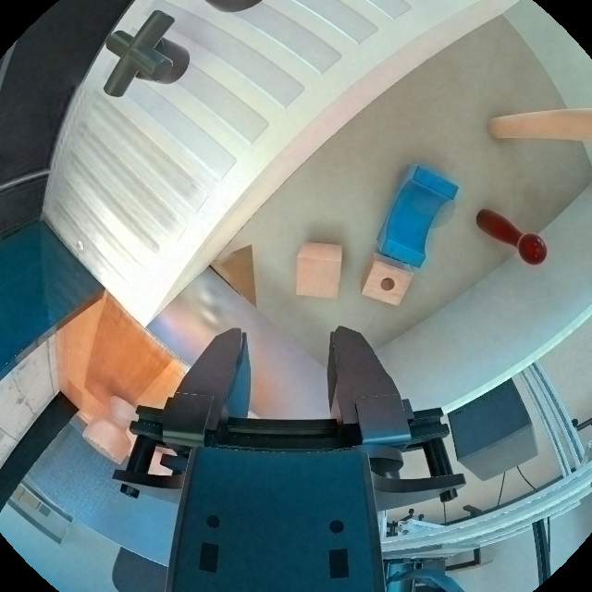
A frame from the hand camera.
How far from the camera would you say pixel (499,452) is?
approx. 33.0 cm
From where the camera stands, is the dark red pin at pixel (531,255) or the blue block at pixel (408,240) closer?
the dark red pin
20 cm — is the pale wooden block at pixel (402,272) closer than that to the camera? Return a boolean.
true
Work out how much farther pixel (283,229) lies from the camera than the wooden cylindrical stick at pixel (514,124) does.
approx. 10.1 cm
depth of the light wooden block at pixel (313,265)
approx. 16.8 cm
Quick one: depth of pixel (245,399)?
approx. 8.9 cm
